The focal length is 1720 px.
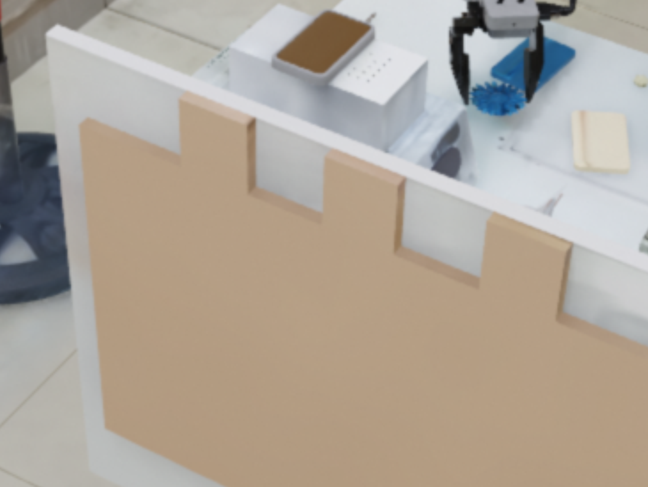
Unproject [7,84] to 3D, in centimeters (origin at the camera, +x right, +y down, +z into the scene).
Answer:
(-45.9, -23.1, 252.2)

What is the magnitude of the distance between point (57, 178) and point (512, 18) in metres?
1.272

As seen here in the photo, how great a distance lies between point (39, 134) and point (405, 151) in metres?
1.376

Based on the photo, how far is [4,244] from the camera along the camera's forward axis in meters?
2.603

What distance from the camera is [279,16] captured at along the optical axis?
5.276 feet

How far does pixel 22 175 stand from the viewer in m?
2.716

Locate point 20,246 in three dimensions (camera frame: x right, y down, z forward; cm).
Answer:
(-45.3, 0.4, 260.2)

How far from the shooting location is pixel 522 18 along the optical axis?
159.6 cm

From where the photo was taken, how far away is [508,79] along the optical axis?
1771 mm

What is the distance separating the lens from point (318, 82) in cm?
152.6

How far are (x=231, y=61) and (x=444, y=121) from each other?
204 millimetres

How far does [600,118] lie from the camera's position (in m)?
1.723

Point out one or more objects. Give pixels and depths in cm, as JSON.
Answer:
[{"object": "cream slab", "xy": [611, 157], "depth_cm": 167.6}, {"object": "blue flower", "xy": [501, 96], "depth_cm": 170.0}, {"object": "shallow rectangular tray", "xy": [311, 59], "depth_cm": 153.9}]

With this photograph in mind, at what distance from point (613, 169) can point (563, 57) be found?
186 mm

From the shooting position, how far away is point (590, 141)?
1.694 metres
